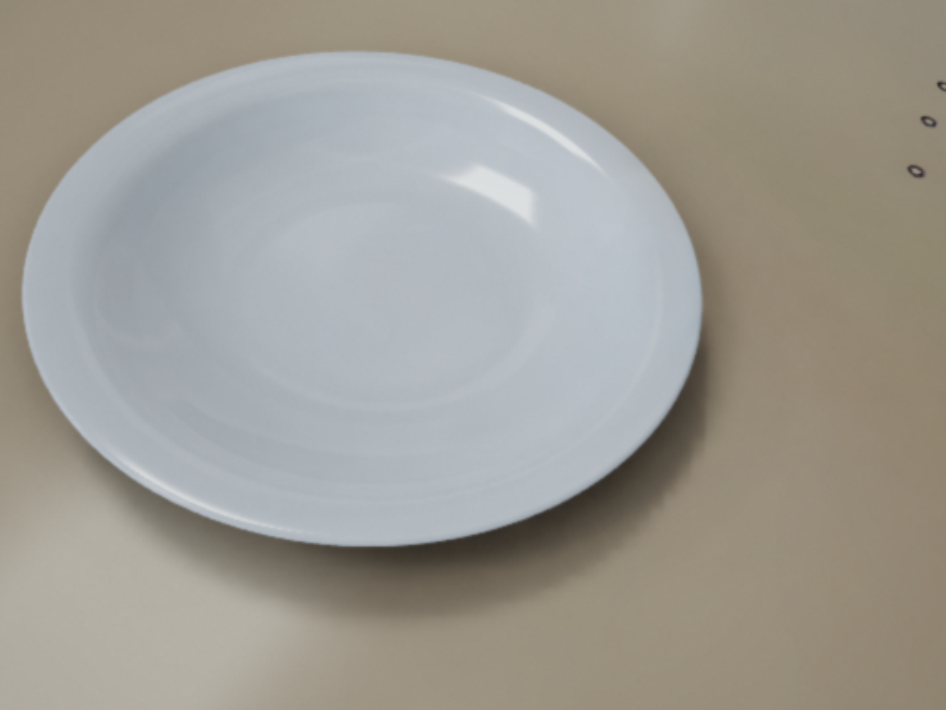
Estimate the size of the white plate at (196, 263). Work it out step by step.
Actual size ~ 16.6 cm
Edge pixels: (22, 299), (703, 299)
Size in the image = 703 - 22 = 681 px
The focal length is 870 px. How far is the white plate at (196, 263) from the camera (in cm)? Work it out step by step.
Distance from the camera = focal length * actual size / size in the image = 870 * 16.6 / 681 = 21.2 cm
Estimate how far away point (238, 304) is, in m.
0.231
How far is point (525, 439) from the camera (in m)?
0.204
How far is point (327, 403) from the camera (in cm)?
21.5
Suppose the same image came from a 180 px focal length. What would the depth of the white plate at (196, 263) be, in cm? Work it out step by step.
Distance from the camera = focal length * actual size / size in the image = 180 * 16.6 / 681 = 4.4 cm
